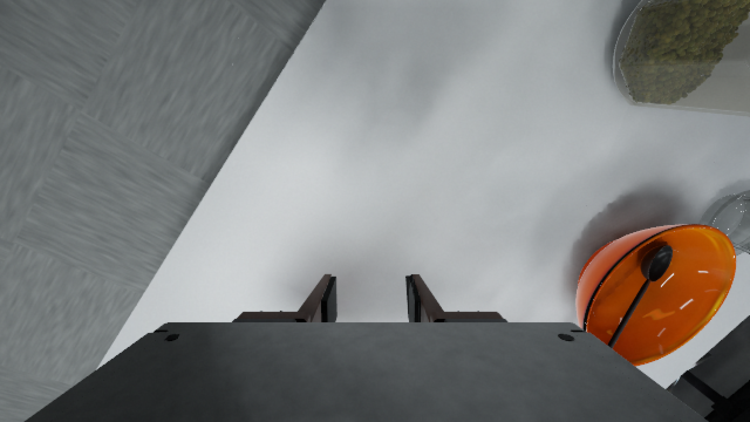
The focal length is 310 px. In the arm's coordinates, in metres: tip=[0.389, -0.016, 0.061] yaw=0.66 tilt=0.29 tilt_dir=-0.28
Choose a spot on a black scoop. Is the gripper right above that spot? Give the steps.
Black scoop: pixel (656, 264)
Spot straight below the gripper: (346, 206)
Error right in the picture ~ 0.403 m
Error up in the picture ~ -0.101 m
Picture right, in the arm's axes = (cos(yaw), sin(yaw)) = (cos(0.66), sin(0.66)) = (0.790, 0.613)
Picture up, in the arm's axes = (-sin(yaw), cos(yaw)) = (-0.613, 0.790)
Move = error right * picture right + error up * picture up = 0.403 * (0.790, 0.613) + (-0.101) * (-0.613, 0.790) = (0.380, 0.167) m
Target = tip + move = (0.389, -0.016) + (0.380, 0.167) = (0.769, 0.151) m
Length of the move = sqrt(0.380**2 + 0.167**2) = 0.415 m
Lined up (within 0.02 m)? 0.415 >= 0.02, so no
